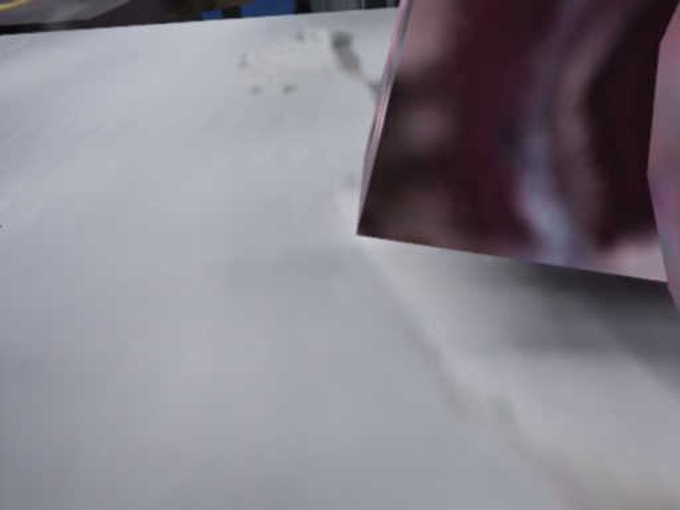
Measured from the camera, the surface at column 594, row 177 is 15.9 centimetres away.
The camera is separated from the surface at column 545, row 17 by 14.0 centimetres.
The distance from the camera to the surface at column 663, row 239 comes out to 8.0 centimetres.
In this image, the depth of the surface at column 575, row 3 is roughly 13.8 centimetres.
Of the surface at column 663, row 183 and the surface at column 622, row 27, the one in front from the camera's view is the surface at column 663, row 183.
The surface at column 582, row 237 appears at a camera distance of 16.9 centimetres.
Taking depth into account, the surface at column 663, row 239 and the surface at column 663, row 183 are 0.9 centimetres apart.
